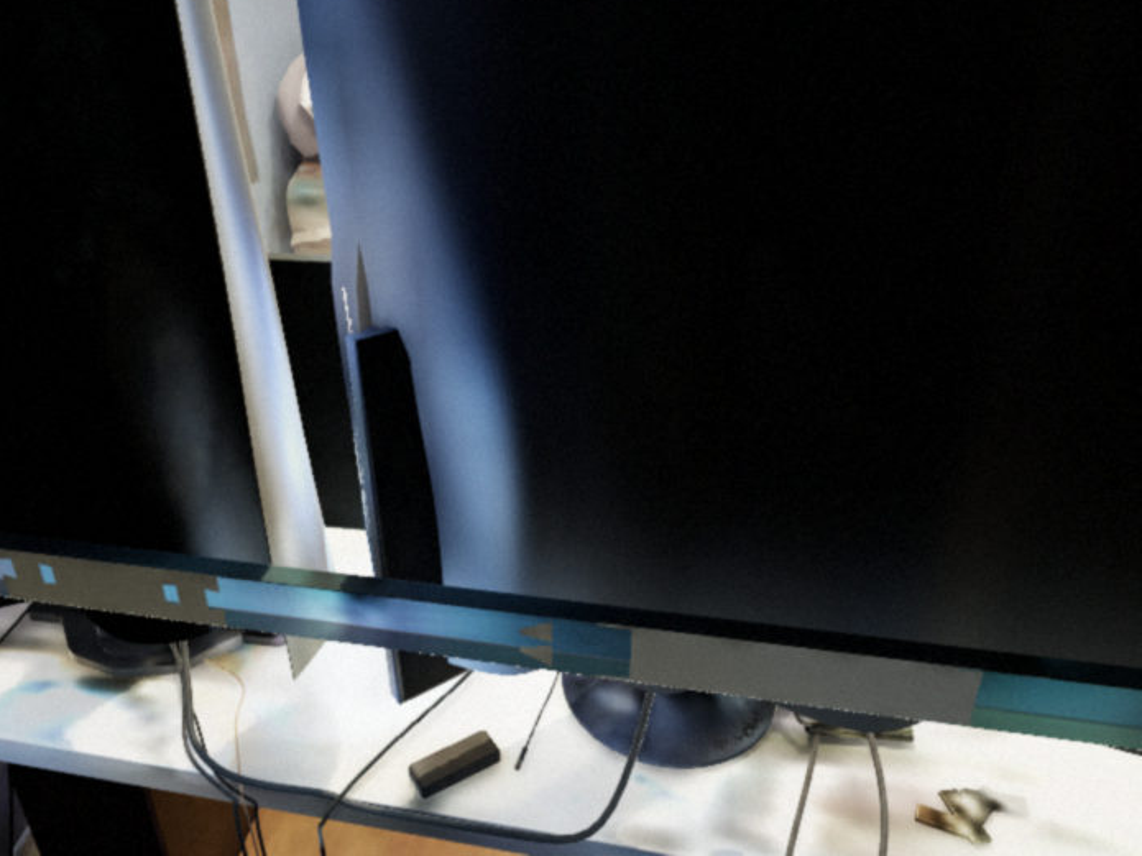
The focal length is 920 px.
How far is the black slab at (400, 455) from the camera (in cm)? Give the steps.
True span ≈ 4.7 cm
Opposite edges: (361, 461), (425, 452)
Span in pixels = √((425 - 361)² + (461 - 452)²) = 65 px
Depth = focal length · true span / span in pixels = 920 · 4.7 / 65 = 66.5 cm
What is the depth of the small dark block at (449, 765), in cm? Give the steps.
True span ≈ 8.0 cm
Opposite edges: (414, 783), (494, 743)
Span in pixels = √((494 - 414)² + (783 - 743)²) = 89 px
Depth = focal length · true span / span in pixels = 920 · 8.0 / 89 = 82.7 cm
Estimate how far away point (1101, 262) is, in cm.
54.7
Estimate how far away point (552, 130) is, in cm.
55.9
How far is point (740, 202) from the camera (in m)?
0.558
